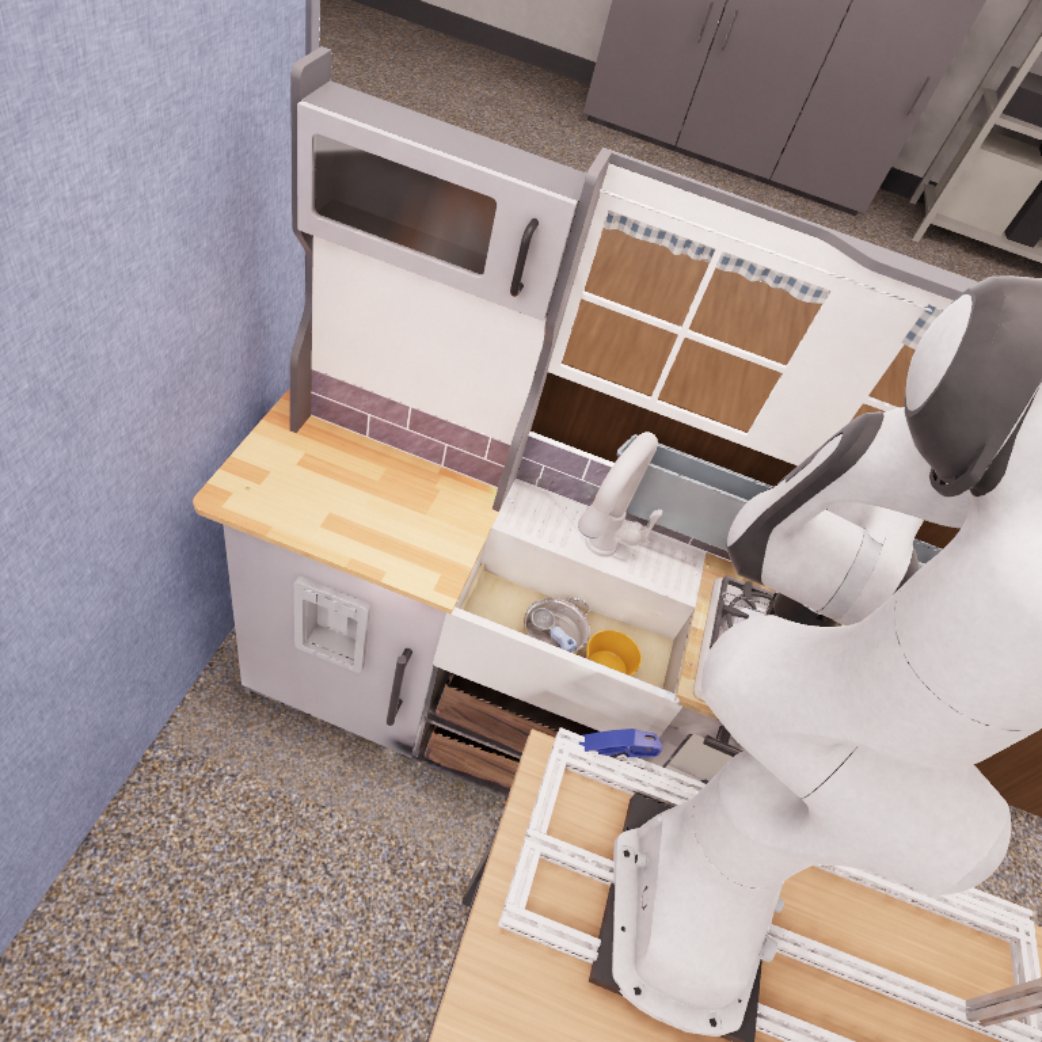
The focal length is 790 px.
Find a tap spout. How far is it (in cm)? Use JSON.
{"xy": [611, 502], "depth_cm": 97.0}
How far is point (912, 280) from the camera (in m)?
0.827
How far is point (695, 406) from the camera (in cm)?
122.4
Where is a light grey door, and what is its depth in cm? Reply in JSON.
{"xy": [348, 620], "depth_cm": 121.1}
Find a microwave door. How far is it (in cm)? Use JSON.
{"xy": [411, 186], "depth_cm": 88.1}
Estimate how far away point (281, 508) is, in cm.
111.6
